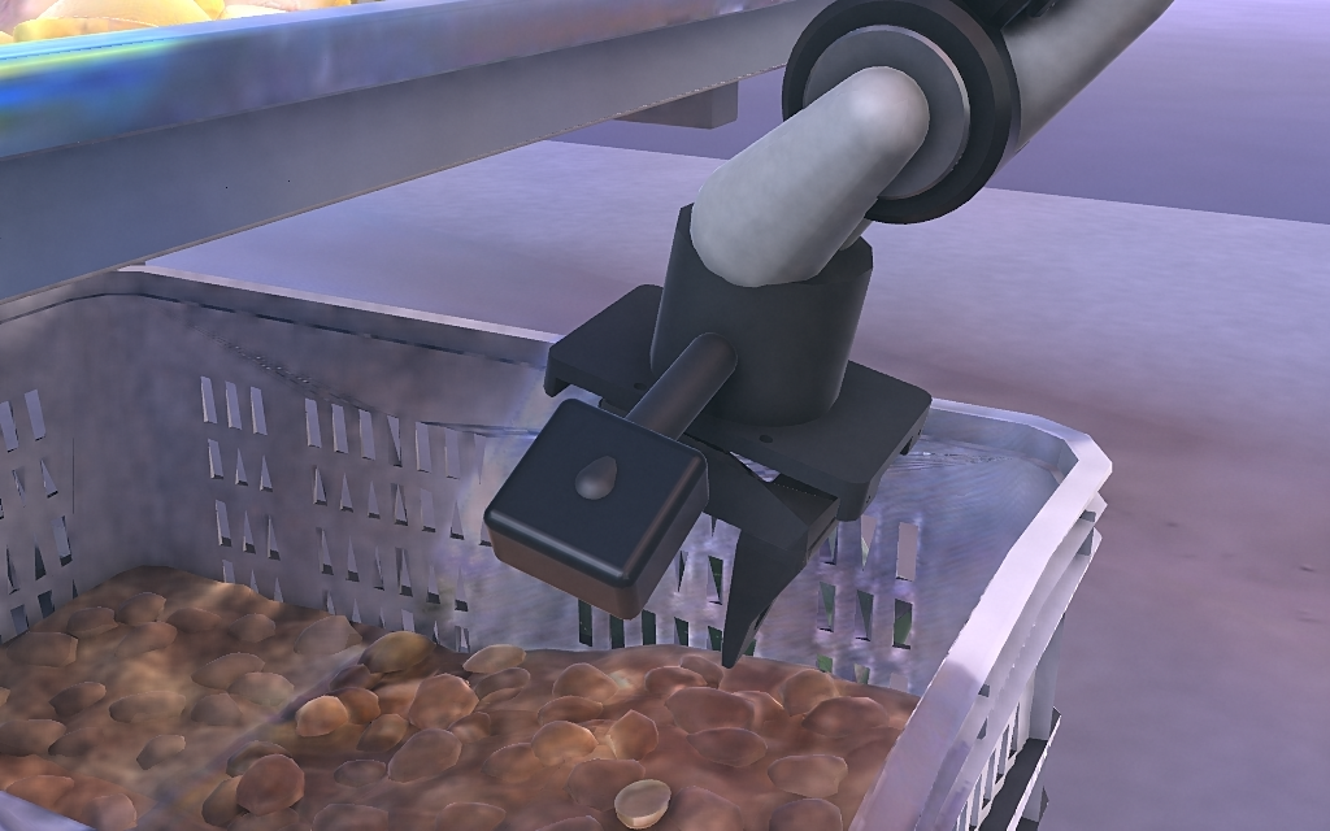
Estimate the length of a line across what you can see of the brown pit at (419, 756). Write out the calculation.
Actual span ≈ 3.2 cm
Opposite edges: (388, 772), (457, 738)
Span in the image = sqrt((457 - 388)^2 + (772 - 738)^2) = 77 px
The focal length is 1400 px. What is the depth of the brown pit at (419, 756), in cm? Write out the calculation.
Distance from the camera = focal length * actual span / span in the image = 1400 * 3.2 / 77 = 58.2 cm
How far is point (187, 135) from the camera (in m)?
0.325
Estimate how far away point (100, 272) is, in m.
0.310
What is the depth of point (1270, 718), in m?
0.849
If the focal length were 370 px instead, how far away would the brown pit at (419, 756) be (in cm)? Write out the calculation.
Distance from the camera = focal length * actual span / span in the image = 370 * 3.2 / 77 = 15.4 cm
